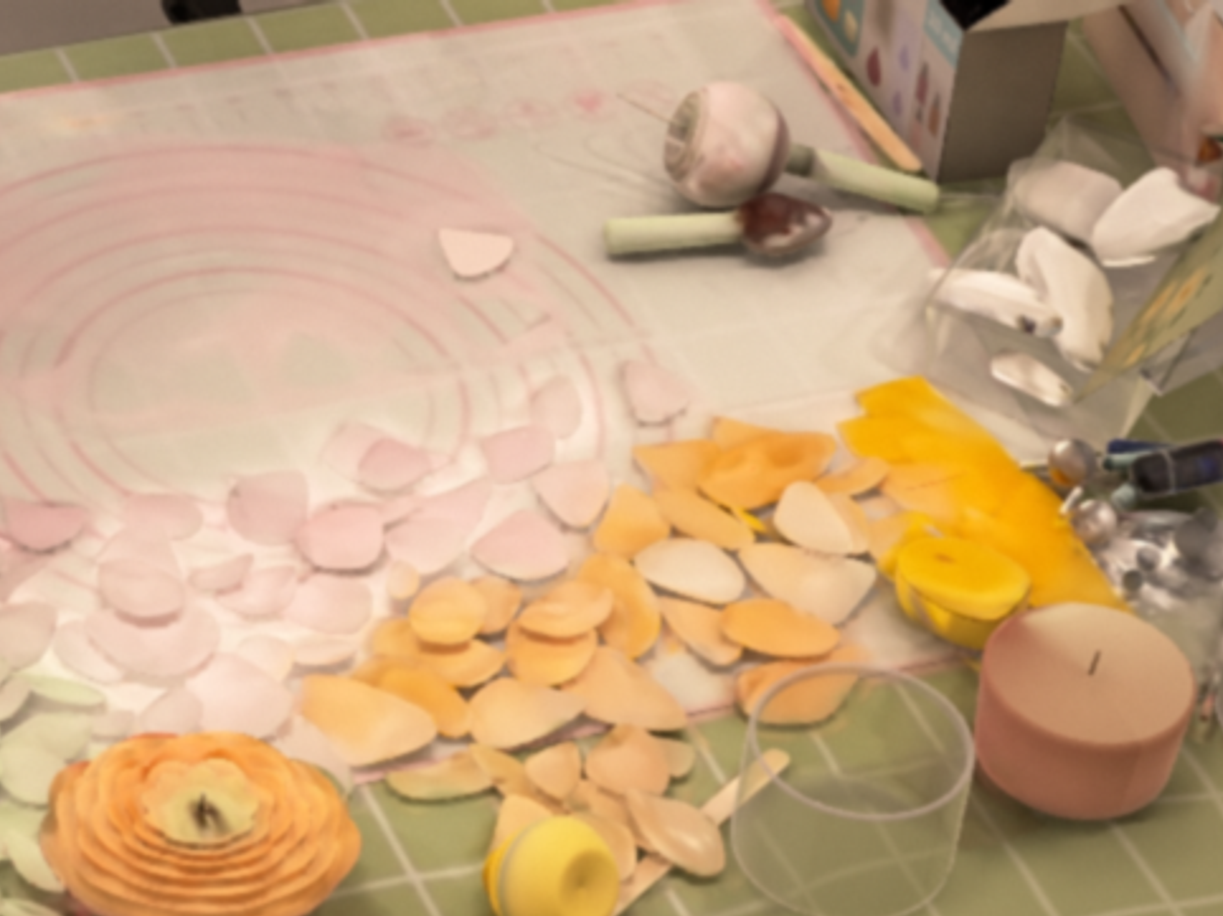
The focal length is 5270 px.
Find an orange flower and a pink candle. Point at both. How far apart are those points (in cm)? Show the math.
Orange flower: at (178, 846), depth ≈ 169.0 cm
Pink candle: at (1115, 711), depth ≈ 180.9 cm
Offset across the image ≈ 31.2 cm
Depth offset = 180.9 - 169.0 = 11.9 cm
Straight-line distance = sqrt(offset across the image^2 + depth offset^2) = sqrt(31.2^2 + 11.9^2) = 33.4 cm
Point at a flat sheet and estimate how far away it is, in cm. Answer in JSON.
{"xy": [171, 227], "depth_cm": 200.7}
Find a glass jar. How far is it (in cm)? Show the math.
Pixel: (841, 815)
Edge pixels: (740, 770), (962, 814)
Size in the image = sqrt((962 - 740)^2 + (814 - 770)^2) = 226 px
Physical size ≈ 7.5 cm
Distance = focal length * physical size / size in the image = 5270 * 7.5 / 226 = 174.9 cm
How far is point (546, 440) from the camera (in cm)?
193.6
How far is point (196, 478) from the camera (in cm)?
190.1
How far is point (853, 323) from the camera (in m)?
2.015
